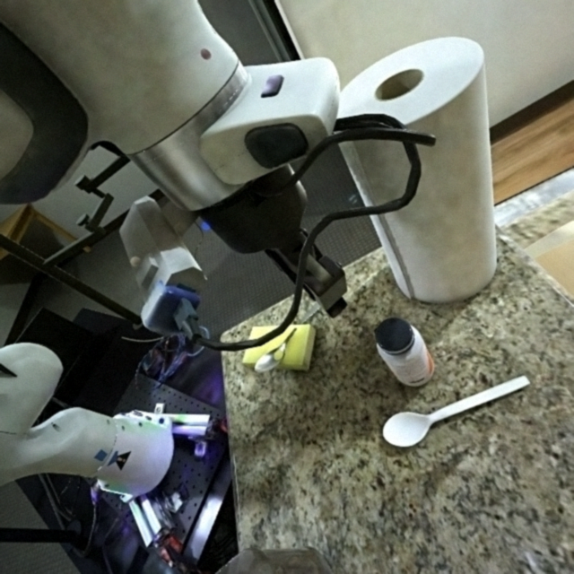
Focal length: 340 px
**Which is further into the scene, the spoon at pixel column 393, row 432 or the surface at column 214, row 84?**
The spoon at pixel column 393, row 432

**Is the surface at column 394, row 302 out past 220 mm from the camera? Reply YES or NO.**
YES

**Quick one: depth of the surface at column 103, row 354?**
About 1236 mm

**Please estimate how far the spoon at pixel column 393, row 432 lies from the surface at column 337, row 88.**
About 372 mm

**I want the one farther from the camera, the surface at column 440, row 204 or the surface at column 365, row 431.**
The surface at column 365, row 431

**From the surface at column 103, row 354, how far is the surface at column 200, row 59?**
About 1291 mm

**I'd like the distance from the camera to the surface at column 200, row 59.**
About 167 mm

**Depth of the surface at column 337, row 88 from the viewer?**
About 189 mm

